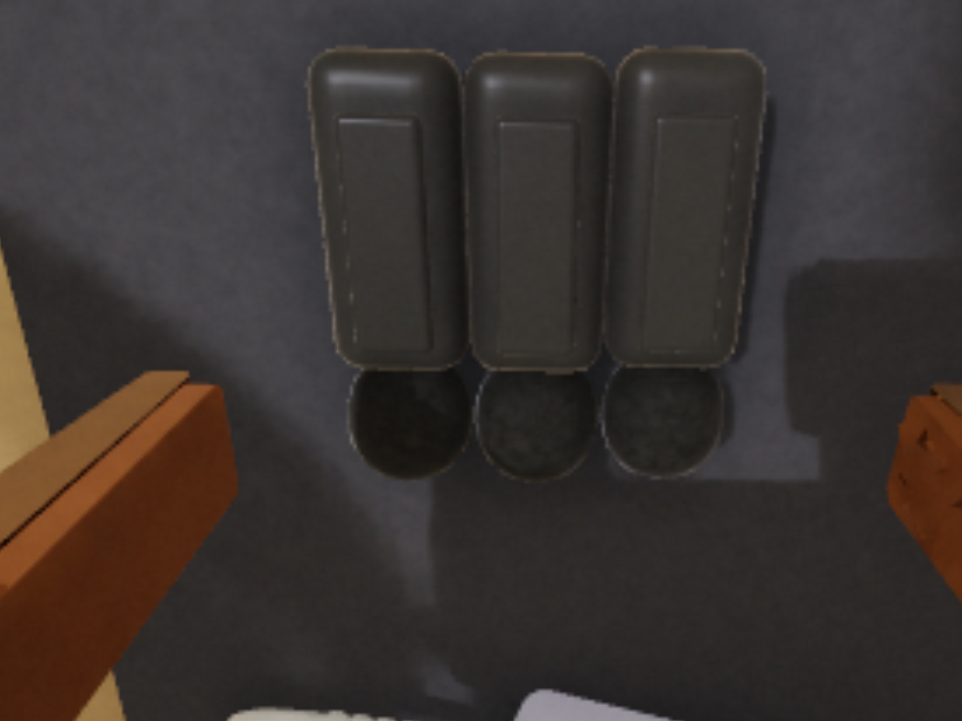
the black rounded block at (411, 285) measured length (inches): 2
